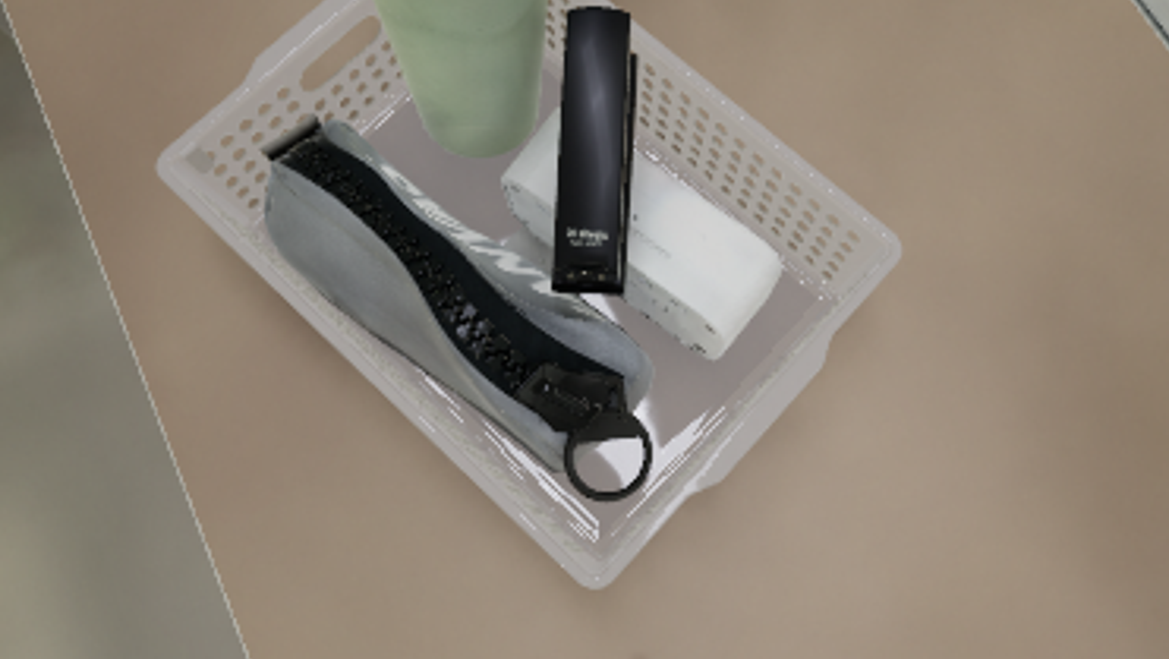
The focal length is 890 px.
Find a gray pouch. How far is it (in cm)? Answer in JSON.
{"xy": [395, 238], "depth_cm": 37.9}
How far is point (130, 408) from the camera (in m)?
1.356
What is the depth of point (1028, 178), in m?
0.502
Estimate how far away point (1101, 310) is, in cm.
48.3
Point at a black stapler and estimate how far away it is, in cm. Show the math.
Pixel: (597, 234)
Endpoints: (587, 293), (604, 6)
Size in the image = √((604 − 587)² + (293 − 6)²) = 288 px
True size ≈ 12.2 cm
Depth = focal length × true size / size in the image = 890 × 12.2 / 288 = 37.7 cm
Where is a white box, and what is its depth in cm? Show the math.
Pixel: (697, 282)
Endpoints: (630, 225), (755, 314)
Size in the image = √((755 − 630)² + (314 − 225)²) = 153 px
True size ≈ 7.2 cm
Depth = focal length × true size / size in the image = 890 × 7.2 / 153 = 41.9 cm
